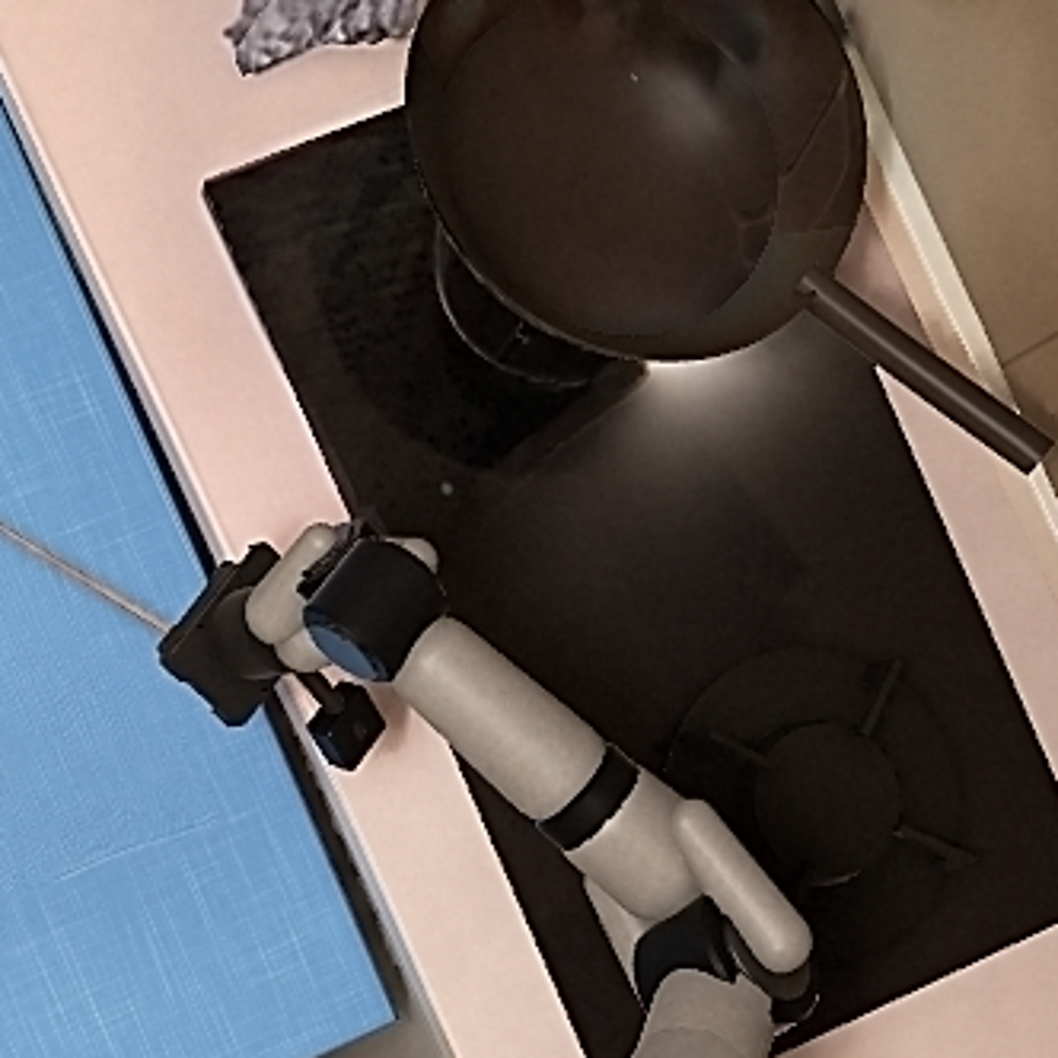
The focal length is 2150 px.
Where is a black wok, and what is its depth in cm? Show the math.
Location: (501, 87)
Opposite edges: (535, 325), (866, 147)
Size in pixels = √((866 − 535)² + (325 − 147)²) = 376 px
True size ≈ 25.5 cm
Depth = focal length × true size / size in pixels = 2150 × 25.5 / 376 = 145.8 cm
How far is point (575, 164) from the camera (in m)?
1.512
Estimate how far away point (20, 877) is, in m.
1.525
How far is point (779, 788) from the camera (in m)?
1.526
